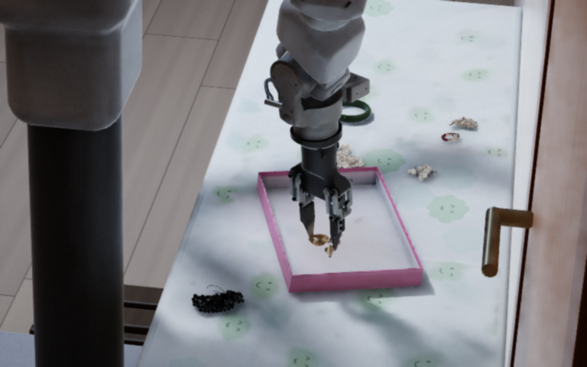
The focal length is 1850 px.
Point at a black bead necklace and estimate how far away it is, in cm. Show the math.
Location: (210, 305)
Edge pixels: (192, 304), (243, 299)
Span in the image = √((243 - 192)² + (304 - 299)²) = 51 px
Physical span ≈ 7.2 cm
Depth = focal length · physical span / span in the image = 1850 · 7.2 / 51 = 261.2 cm
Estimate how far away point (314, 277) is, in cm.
263.7
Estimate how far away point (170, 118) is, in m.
4.275
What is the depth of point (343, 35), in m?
2.267
